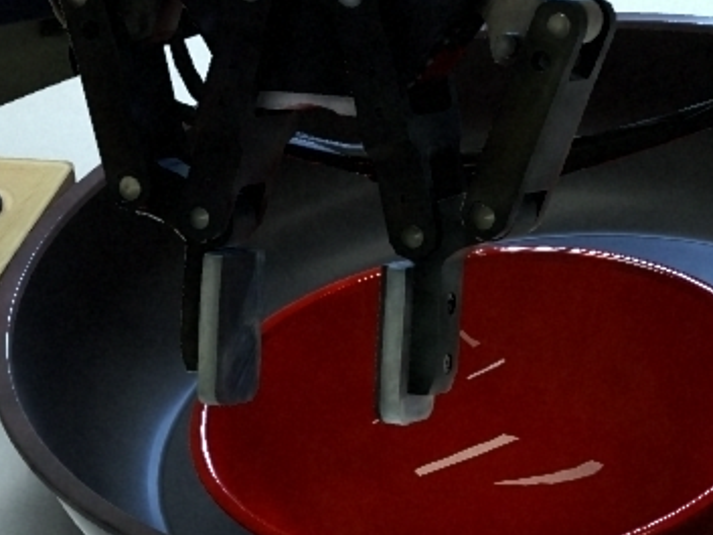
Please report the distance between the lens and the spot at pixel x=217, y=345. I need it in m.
1.04 m
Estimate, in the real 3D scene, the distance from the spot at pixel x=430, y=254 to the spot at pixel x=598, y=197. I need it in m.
0.36 m
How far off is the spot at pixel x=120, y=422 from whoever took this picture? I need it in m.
1.29 m
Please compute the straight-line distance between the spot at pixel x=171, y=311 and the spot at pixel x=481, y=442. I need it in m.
0.13 m
